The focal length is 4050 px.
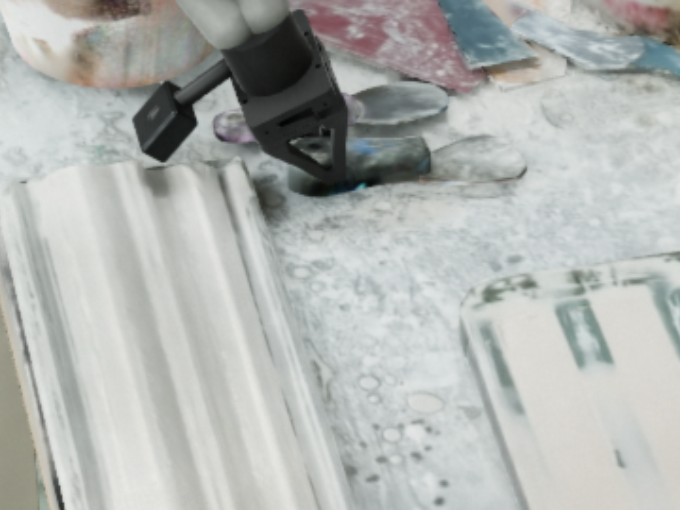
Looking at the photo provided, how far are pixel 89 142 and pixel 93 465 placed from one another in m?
0.397

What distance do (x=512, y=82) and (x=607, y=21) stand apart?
110 millimetres

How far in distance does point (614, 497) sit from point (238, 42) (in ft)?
1.438

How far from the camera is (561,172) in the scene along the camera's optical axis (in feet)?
9.580

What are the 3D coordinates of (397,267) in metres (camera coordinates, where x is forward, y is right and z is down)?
(2.827, 0.040, 0.009)

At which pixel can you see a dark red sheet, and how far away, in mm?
[395, 14], 3064 mm

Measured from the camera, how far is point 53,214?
2830 millimetres

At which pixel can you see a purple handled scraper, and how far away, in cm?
(393,101), 297.0 cm

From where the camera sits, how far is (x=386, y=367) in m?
2.736

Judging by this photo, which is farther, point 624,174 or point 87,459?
point 624,174

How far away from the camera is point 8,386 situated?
325.5 centimetres

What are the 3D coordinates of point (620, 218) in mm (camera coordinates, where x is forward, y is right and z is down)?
(2875, 199, -26)

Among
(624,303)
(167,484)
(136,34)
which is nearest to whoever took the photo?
(167,484)

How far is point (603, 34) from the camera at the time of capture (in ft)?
10.010

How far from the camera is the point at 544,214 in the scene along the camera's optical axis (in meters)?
2.879

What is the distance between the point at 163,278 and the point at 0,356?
49.3 cm

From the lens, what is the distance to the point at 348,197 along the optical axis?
2.894m

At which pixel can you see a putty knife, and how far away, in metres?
(371, 161), 2.891 metres

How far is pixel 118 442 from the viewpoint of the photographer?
262.7 centimetres

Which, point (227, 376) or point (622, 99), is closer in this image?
point (227, 376)
